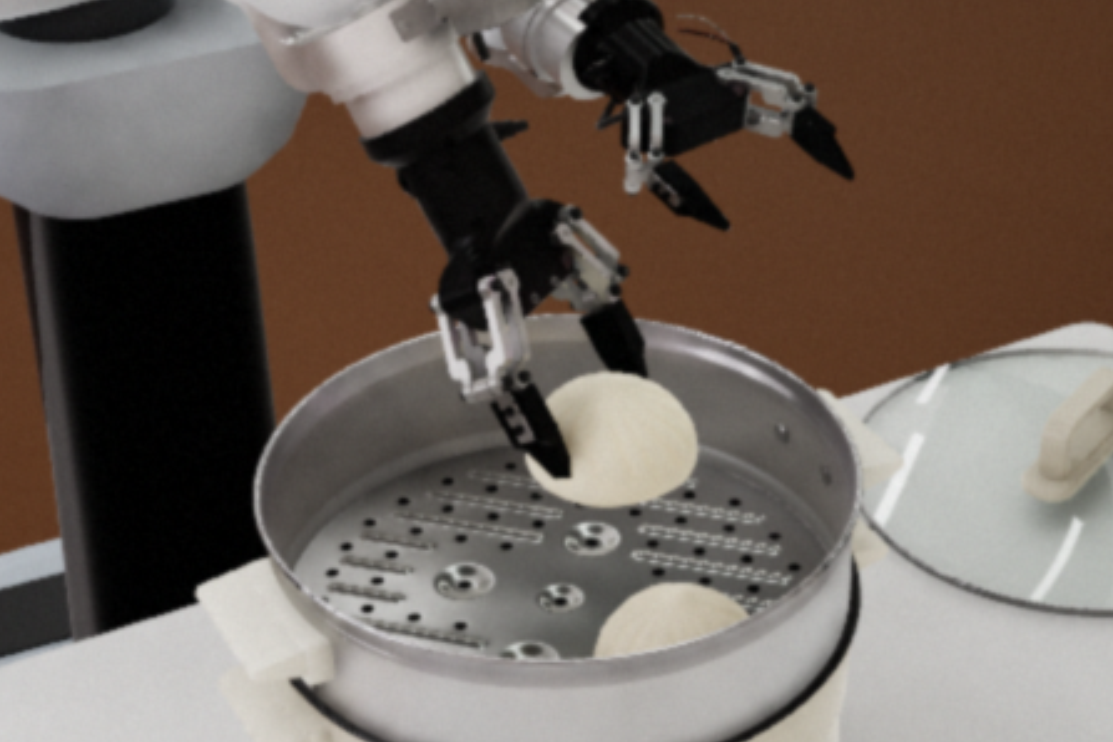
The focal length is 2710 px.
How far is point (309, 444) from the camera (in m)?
1.413
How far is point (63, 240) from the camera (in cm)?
177.8
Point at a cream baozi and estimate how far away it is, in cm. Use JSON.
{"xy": [638, 451], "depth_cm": 129.8}
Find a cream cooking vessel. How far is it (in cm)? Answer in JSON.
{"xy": [297, 715], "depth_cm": 131.6}
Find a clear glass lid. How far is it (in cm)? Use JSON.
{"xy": [1079, 501], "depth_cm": 163.3}
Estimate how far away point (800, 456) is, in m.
1.414
